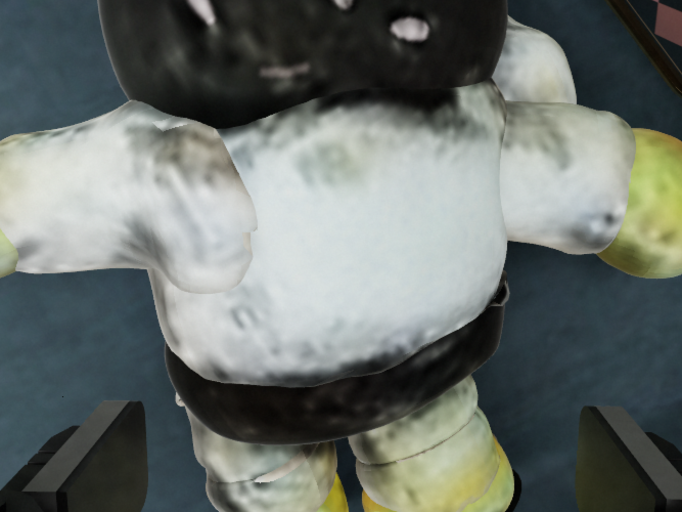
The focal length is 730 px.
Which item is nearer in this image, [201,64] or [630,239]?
[201,64]

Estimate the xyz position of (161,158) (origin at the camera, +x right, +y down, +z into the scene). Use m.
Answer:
(-0.033, -0.018, 0.135)

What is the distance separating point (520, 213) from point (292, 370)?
0.058 meters

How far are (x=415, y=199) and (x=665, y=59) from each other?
9.6cm

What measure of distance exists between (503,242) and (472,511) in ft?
0.216

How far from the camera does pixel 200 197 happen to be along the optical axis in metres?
0.134

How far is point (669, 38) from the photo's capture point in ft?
0.583

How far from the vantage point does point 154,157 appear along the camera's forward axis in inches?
5.35

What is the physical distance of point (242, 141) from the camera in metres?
0.135

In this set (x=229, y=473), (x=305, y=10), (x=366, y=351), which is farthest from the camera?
(x=229, y=473)

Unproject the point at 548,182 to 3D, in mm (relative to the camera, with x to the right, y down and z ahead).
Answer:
(44, -15, 152)

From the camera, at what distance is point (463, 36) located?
13.9 centimetres

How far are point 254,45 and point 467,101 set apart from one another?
4.4 centimetres

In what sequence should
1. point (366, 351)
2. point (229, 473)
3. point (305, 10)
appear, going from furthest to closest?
point (229, 473), point (366, 351), point (305, 10)

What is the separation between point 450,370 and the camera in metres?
0.163

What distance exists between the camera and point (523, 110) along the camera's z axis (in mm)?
157

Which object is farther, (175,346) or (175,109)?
(175,346)

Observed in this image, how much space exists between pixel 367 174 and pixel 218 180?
0.027m

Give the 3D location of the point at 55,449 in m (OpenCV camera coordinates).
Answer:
(-0.050, 0.034, 0.129)

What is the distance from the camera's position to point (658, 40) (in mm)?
184

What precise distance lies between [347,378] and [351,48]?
66 mm

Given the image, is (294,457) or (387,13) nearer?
(387,13)

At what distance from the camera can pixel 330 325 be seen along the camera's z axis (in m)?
0.141
